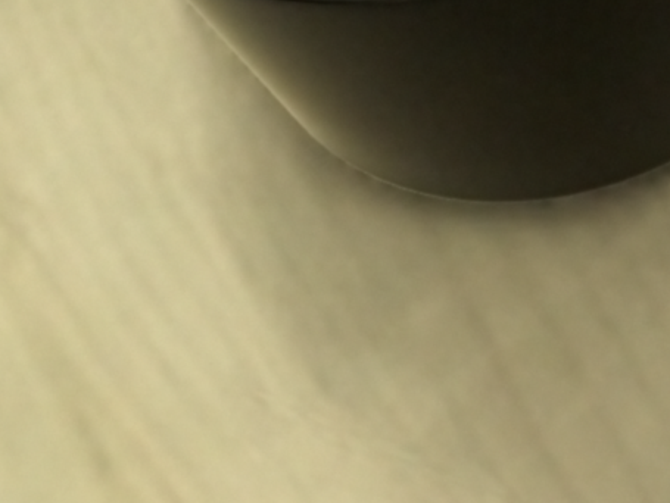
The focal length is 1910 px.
Operator: Between the point at column 120, row 16 and the point at column 664, row 280, what's closest to the camera?
Robot: point at column 664, row 280
Operator: Where along the depth axis is the point at column 286, row 102, counting from the camera? (Unit: cm)
Robot: 24.9
Operator: How much distance separates the camera from the point at column 399, row 234? (Unit: cm)
Robot: 25.7
Operator: How far is the point at column 333, row 152 from me, looking through this camera? (Unit: cm)
Robot: 26.0
